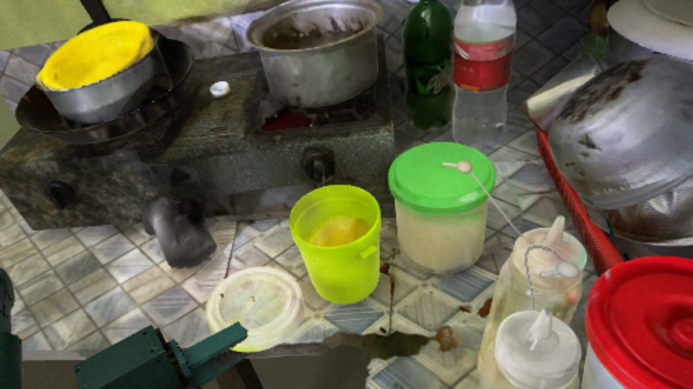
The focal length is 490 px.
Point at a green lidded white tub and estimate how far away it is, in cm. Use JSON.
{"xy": [424, 235], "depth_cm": 66.2}
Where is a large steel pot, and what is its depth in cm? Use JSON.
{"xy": [318, 57], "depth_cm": 69.1}
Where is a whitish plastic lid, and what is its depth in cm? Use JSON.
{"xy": [280, 309], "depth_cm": 61.4}
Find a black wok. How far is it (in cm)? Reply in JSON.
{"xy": [33, 111], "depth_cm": 84.2}
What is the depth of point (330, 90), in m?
0.727
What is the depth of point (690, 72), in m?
0.504
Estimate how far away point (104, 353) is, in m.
0.510
